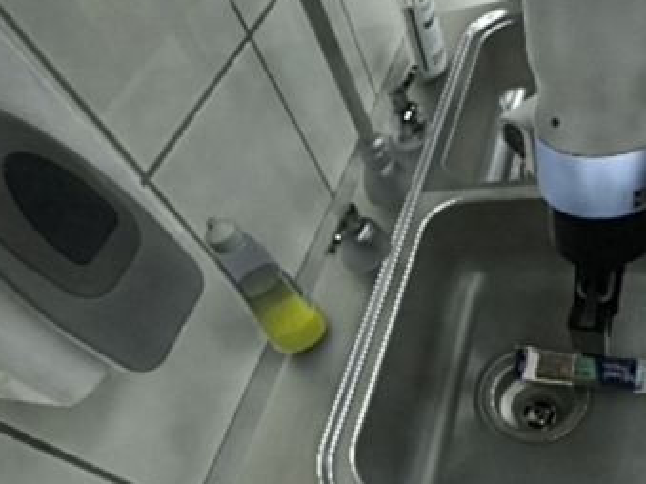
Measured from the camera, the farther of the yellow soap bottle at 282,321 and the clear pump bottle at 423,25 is the clear pump bottle.
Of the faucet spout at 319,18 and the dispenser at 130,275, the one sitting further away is the faucet spout.
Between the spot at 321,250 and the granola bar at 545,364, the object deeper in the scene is the spot at 321,250.
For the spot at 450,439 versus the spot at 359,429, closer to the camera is the spot at 359,429.
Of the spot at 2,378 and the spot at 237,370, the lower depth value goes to the spot at 2,378.
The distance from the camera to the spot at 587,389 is 0.50 m.
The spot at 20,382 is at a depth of 0.27 m.
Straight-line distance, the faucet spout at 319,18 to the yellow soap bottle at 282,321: 0.27 m.
